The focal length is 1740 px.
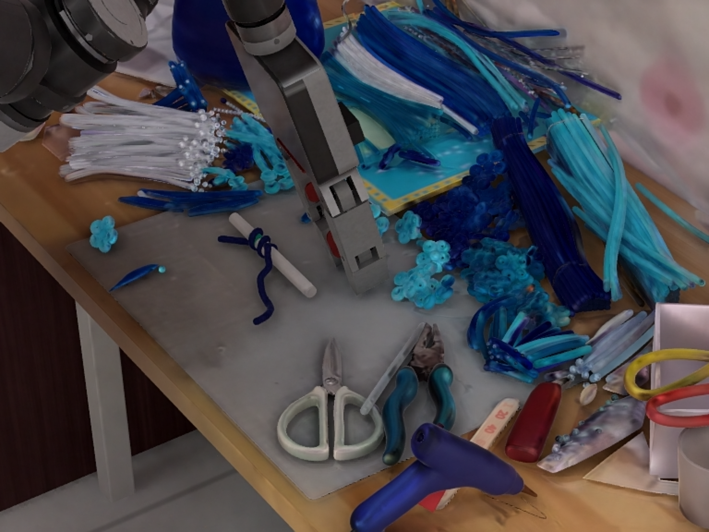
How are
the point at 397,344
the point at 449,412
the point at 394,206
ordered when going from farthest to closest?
the point at 394,206, the point at 397,344, the point at 449,412

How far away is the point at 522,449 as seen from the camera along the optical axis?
1415 mm

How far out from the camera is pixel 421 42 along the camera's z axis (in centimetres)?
196.3

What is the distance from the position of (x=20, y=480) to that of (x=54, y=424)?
0.095 m

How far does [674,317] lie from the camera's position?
148.7 centimetres

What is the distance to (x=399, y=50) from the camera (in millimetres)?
1943

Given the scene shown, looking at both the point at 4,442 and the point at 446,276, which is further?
the point at 4,442

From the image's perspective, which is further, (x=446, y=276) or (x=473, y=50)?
(x=473, y=50)

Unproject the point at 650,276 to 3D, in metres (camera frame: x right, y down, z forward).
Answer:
(0.271, 0.010, 1.595)

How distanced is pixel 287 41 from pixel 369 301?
0.279 meters

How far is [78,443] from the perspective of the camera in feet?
8.098

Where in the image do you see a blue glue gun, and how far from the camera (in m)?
[475,470], 1.332 m

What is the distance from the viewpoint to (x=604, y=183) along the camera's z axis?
66.58 inches

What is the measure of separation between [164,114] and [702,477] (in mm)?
748

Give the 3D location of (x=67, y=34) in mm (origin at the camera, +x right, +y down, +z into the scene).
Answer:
(-193, -156, 1175)

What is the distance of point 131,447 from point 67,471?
10.2 centimetres

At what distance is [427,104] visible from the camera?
1.843m

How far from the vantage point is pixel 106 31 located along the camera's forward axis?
3.809 feet

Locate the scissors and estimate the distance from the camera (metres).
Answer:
[331, 364], 1.526 metres
